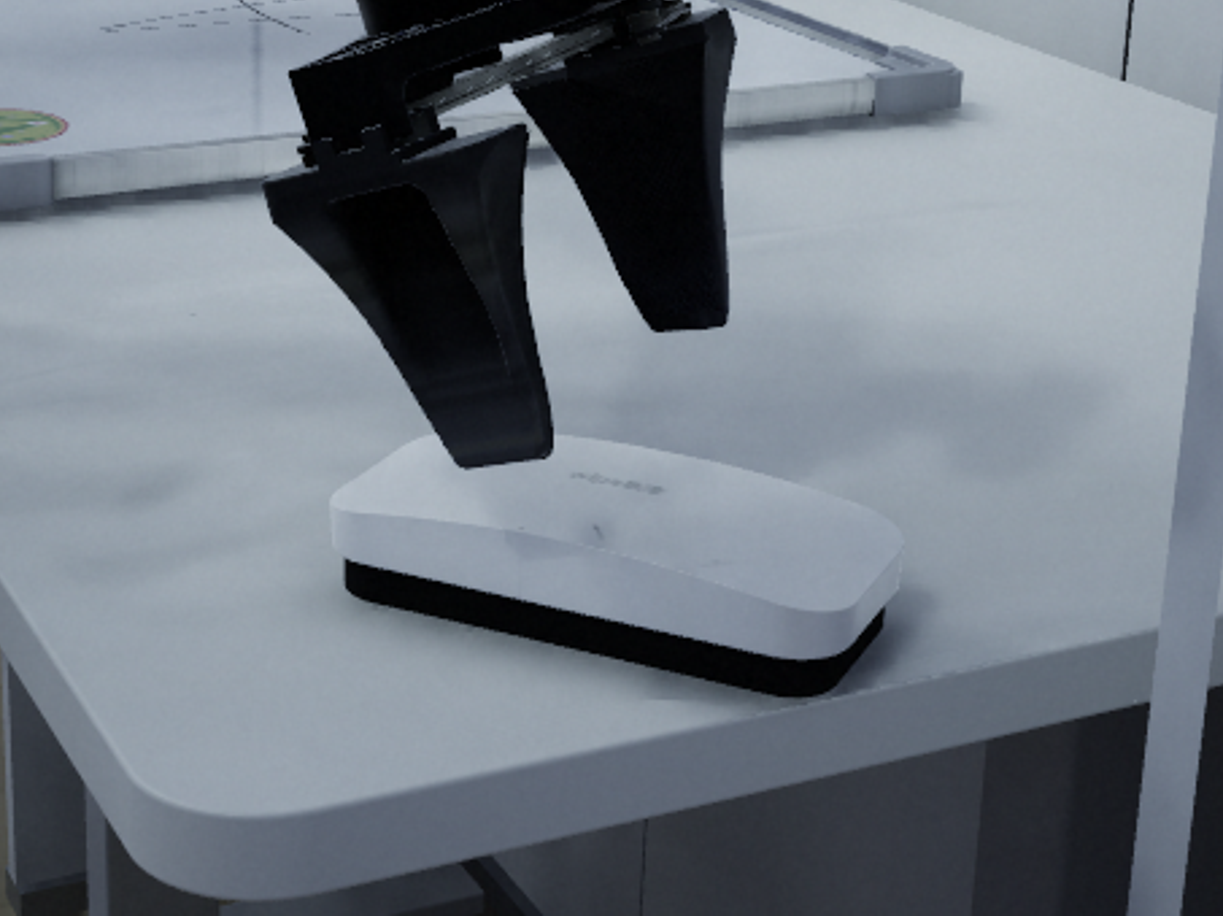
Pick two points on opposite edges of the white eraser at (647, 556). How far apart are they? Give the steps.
Physical span ≈ 13.0 cm
Edges: (345, 486), (885, 611)
Apparent span = √((885 - 345)² + (611 - 486)²) = 554 px
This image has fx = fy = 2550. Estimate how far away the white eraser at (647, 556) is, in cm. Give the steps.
Depth = focal length · physical span / apparent span = 2550 · 13.0 / 554 = 59.8 cm
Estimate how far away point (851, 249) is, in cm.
88.4
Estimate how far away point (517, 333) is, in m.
0.525
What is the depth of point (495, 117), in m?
0.965
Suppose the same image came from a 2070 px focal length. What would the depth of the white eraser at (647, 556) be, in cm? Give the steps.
Depth = focal length · physical span / apparent span = 2070 · 13.0 / 554 = 48.6 cm
